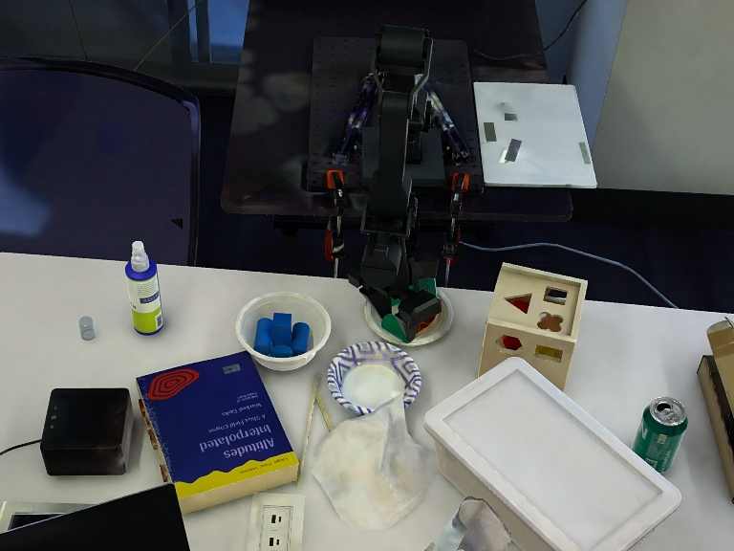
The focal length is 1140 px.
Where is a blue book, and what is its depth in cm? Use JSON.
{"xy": [245, 450], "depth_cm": 169.9}
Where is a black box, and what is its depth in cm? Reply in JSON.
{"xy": [71, 424], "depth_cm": 169.1}
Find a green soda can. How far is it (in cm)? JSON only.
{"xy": [664, 438], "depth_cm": 168.0}
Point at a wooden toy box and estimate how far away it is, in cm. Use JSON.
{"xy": [533, 334], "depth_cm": 176.1}
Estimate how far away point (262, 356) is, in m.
1.810
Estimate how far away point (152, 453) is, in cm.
174.3
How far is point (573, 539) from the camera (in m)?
1.525
